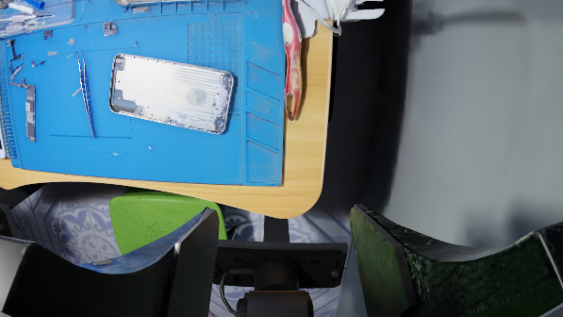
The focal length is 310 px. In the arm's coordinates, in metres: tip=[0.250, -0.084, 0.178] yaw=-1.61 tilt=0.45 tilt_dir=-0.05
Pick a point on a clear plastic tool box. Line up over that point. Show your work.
Clear plastic tool box: at (64, 9)
Going straight down, the gripper lands at: (276, 107)
Gap right in the image ≈ -0.273 m
Gap up in the image ≈ 0.149 m
Image right, in the arm's axes = (cos(yaw), sin(yaw)) = (cos(-1.61), sin(-1.61)) = (-0.039, -0.999)
Image up, in the arm's axes = (-sin(yaw), cos(yaw)) = (0.999, -0.039)
Move = gap right × image right + gap up × image up = -0.273 × (-0.039, -0.999) + 0.149 × (0.999, -0.039) = (0.159, 0.267) m
Goal = tip + move = (0.250, -0.084) + (0.159, 0.267) = (0.409, 0.183) m
Length of the move = √(0.159² + 0.267²) = 0.311 m
Lined up before the move (within 0.02 m)? 0.311 ≥ 0.02, so no
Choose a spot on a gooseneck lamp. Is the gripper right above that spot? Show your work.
Gooseneck lamp: at (321, 4)
Going straight down, the gripper lands at: (276, 107)
Gap right in the image ≈ 0.055 m
Gap up in the image ≈ 0.120 m
Image right, in the arm's axes = (cos(yaw), sin(yaw)) = (cos(-1.61), sin(-1.61)) = (-0.039, -0.999)
Image up, in the arm's axes = (-sin(yaw), cos(yaw)) = (0.999, -0.039)
Move = gap right × image right + gap up × image up = 0.055 × (-0.039, -0.999) + 0.120 × (0.999, -0.039) = (0.118, -0.060) m
Goal = tip + move = (0.250, -0.084) + (0.118, -0.060) = (0.368, -0.144) m
Length of the move = √(0.118² + (-0.060)²) = 0.132 m
Lined up (within 0.02 m)? 0.132 ≥ 0.02, so no
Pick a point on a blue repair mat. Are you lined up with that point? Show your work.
Blue repair mat: at (57, 134)
Going straight down, the gripper lands at: (276, 107)
Gap right in the image ≈ -0.319 m
Gap up in the image ≈ -0.023 m
Image right, in the arm's axes = (cos(yaw), sin(yaw)) = (cos(-1.61), sin(-1.61)) = (-0.039, -0.999)
Image up, in the arm's axes = (-sin(yaw), cos(yaw)) = (0.999, -0.039)
Move = gap right × image right + gap up × image up = -0.319 × (-0.039, -0.999) + (-0.023) × (0.999, -0.039) = (-0.011, 0.320) m
Goal = tip + move = (0.250, -0.084) + (-0.011, 0.320) = (0.239, 0.236) m
Length of the move = √((-0.011)² + 0.320²) = 0.320 m
Lined up (within 0.02 m)? 0.320 ≥ 0.02, so no
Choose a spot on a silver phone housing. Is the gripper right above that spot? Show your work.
Silver phone housing: at (137, 88)
Going straight down, the gripper lands at: (276, 107)
Gap right in the image ≈ -0.172 m
Gap up in the image ≈ 0.033 m
Image right, in the arm's axes = (cos(yaw), sin(yaw)) = (cos(-1.61), sin(-1.61)) = (-0.039, -0.999)
Image up, in the arm's axes = (-sin(yaw), cos(yaw)) = (0.999, -0.039)
Move = gap right × image right + gap up × image up = -0.172 × (-0.039, -0.999) + 0.033 × (0.999, -0.039) = (0.040, 0.171) m
Goal = tip + move = (0.250, -0.084) + (0.040, 0.171) = (0.290, 0.087) m
Length of the move = √(0.040² + 0.171²) = 0.176 m
Lined up (within 0.02 m)? 0.176 ≥ 0.02, so no
